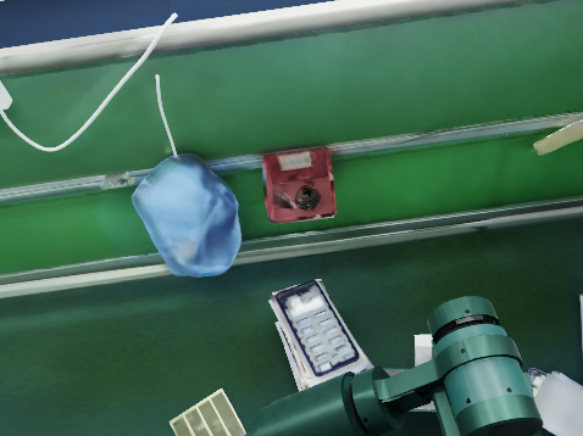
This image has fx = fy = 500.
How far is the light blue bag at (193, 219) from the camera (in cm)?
83.5
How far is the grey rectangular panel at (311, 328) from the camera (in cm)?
80.9
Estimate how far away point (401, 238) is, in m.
1.02
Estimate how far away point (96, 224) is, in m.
0.94
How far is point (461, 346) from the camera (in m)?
0.34
